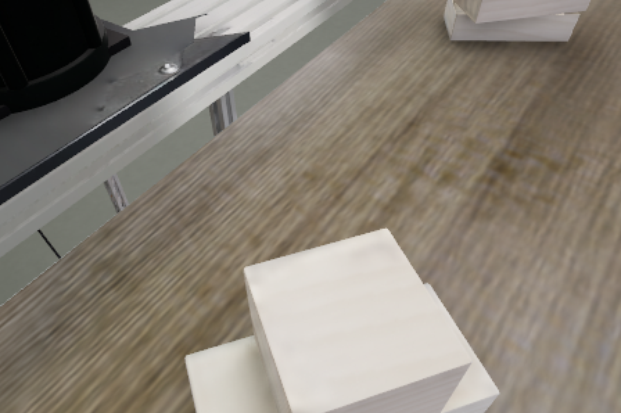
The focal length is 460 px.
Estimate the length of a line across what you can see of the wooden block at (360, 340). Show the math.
True size ≈ 3.4 cm
Opposite edges: (264, 371), (443, 314)
Size in pixels = √((443 − 264)² + (371 − 314)²) = 188 px
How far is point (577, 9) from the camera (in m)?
0.236
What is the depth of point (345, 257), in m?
0.088
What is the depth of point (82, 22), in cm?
21.1
